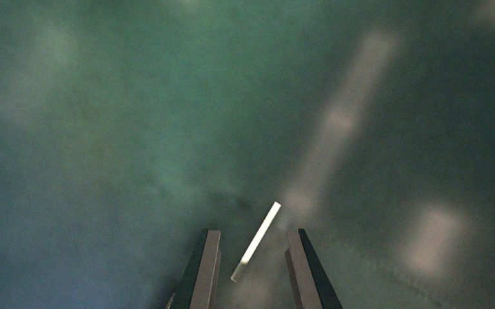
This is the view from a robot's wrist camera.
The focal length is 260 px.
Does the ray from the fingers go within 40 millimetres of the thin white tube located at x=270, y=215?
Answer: yep
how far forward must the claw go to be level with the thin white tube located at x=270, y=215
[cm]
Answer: about 1.7 centimetres
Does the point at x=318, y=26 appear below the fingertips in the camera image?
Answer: nope
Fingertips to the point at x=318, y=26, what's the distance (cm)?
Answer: about 17.3 centimetres
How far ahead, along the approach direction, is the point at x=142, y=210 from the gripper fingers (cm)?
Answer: about 2.4 centimetres
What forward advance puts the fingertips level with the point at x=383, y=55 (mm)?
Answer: about 72 millimetres
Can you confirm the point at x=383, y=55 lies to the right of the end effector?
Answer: yep
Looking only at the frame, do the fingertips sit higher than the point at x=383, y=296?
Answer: yep
